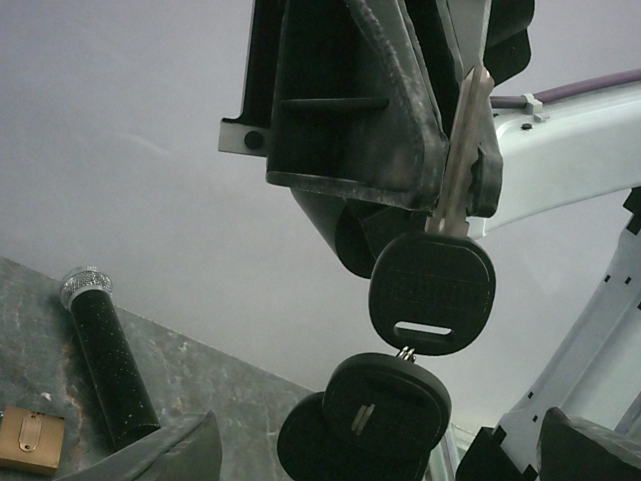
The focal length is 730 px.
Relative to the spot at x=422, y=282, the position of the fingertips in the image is lower.
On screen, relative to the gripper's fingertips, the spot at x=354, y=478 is lower.
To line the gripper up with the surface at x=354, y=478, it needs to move 0.3 cm to the left.
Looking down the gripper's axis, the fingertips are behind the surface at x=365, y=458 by 2.3 cm.
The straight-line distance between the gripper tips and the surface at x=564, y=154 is 28.3 cm.
